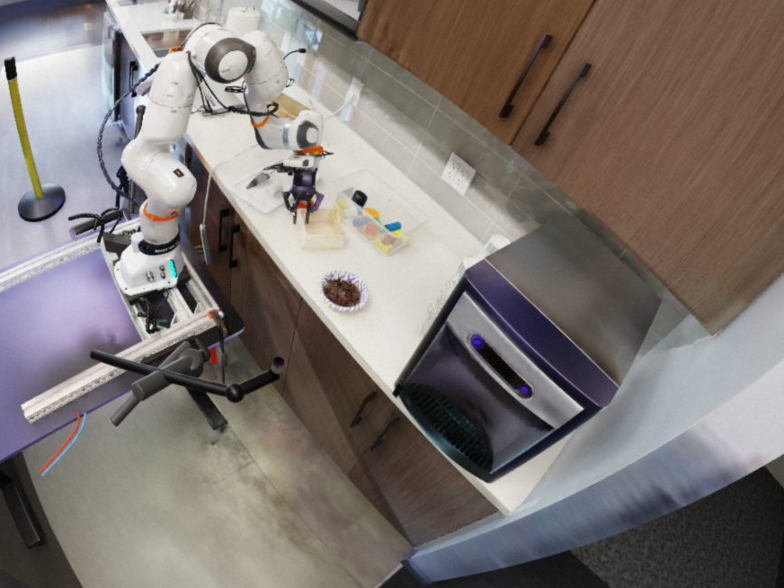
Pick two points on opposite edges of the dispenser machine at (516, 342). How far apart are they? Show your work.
Real size: about 36.2 cm
Opposite edges: (455, 286), (596, 415)
Size in pixels = sqrt((596 - 455)^2 + (415 - 286)^2) = 191 px
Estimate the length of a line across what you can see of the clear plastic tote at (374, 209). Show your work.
Real size: about 34.1 cm
Opposite edges: (338, 178), (411, 240)
Size in pixels = sqrt((411 - 338)^2 + (240 - 178)^2) = 96 px
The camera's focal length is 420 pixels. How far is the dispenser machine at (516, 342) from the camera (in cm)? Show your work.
Depth = focal length * real size / size in pixels = 420 * 36.2 / 191 = 79.6 cm
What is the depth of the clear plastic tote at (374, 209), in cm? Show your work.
Depth = focal length * real size / size in pixels = 420 * 34.1 / 96 = 149.2 cm
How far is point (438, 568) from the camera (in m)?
1.263
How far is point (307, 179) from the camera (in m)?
1.216
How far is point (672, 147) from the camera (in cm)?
68.4
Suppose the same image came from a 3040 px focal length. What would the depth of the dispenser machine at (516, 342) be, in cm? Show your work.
Depth = focal length * real size / size in pixels = 3040 * 36.2 / 191 = 576.2 cm
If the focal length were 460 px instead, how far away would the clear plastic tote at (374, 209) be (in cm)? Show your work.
Depth = focal length * real size / size in pixels = 460 * 34.1 / 96 = 163.4 cm
